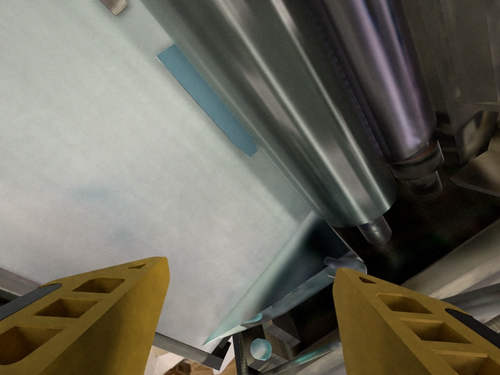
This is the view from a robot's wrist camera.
### Give the sideways, vertical and forward/back distances from the fingertips to the spot at pixel [214, 110]. (Unit: mm)
left 36, then up 50, then forward 121

### Needed: the hand-frame displacement taking the fingertips to the spot at pixel [114, 6]. (Unit: mm)
left 92, then up 115, then forward 103

### How far does the spot at pixel [161, 55] sit to either side of the jaws? (Unit: mm)
left 69

### Tell me whether the jaws would still fall short of the spot at pixel [161, 55] once pushed 190 millimeters along their axis.
nope

### Give the up/down error between the gripper's forward axis and the spot at pixel [161, 55], measured in the wrist camera view. (Unit: mm)
up 88

